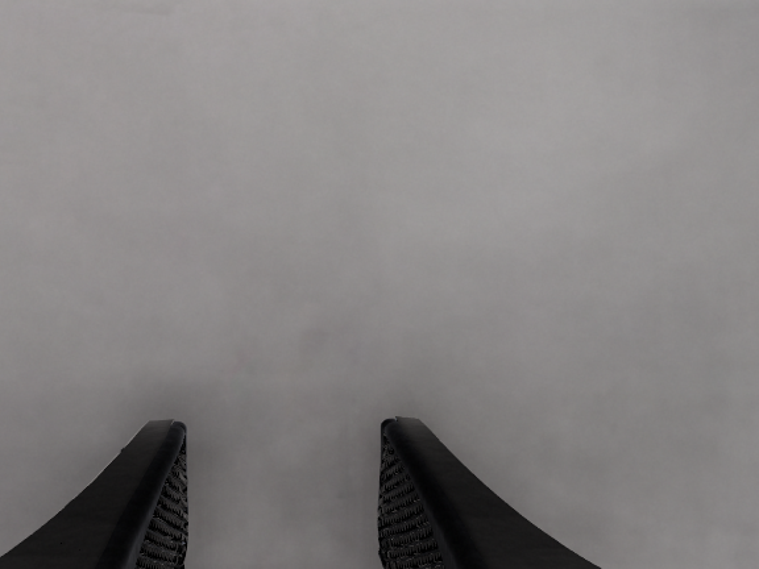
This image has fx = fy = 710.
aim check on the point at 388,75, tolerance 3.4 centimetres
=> No
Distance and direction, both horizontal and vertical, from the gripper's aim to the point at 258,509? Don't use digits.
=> Left by one centimetre and down by three centimetres
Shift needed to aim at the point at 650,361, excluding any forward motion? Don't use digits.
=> Right by eight centimetres and up by zero centimetres
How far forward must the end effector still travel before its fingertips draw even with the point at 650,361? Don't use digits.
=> Three centimetres
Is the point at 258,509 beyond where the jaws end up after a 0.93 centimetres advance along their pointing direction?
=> Yes
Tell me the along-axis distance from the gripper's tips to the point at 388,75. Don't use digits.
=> Six centimetres
